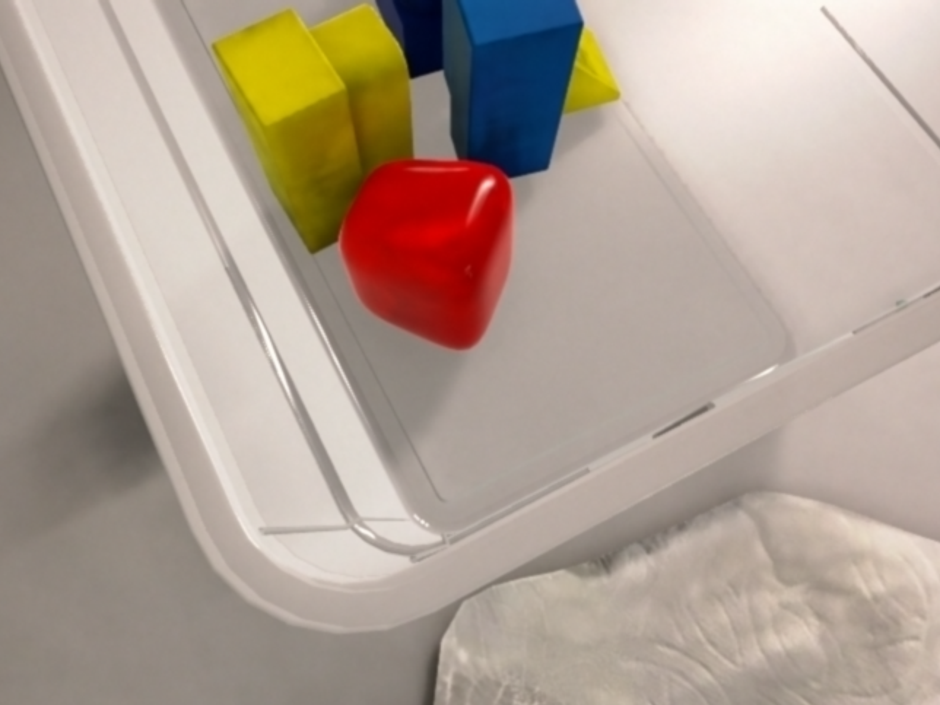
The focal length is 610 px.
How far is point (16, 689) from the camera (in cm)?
18.4
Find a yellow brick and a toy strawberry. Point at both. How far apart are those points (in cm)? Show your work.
Yellow brick: pixel (304, 102), depth ≈ 15.7 cm
Toy strawberry: pixel (445, 260), depth ≈ 16.0 cm
Gap in the image plane ≈ 5.4 cm
Depth gap = 16.0 - 15.7 = 0.3 cm
Total distance = √(gap in the image plane² + depth gap²) = √(5.4² + 0.3²) = 5.4 cm
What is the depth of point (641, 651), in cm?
17.8
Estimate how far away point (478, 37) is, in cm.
16.3
